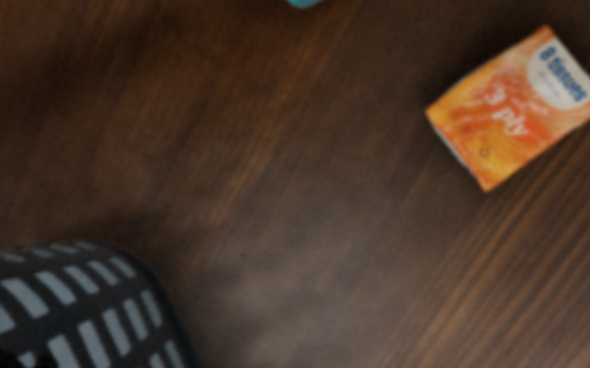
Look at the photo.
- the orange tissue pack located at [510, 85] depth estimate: 12.0 inches
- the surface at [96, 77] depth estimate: 14.6 inches
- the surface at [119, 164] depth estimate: 14.7 inches
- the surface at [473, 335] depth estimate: 13.4 inches
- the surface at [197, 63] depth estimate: 14.1 inches
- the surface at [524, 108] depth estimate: 12.1 inches
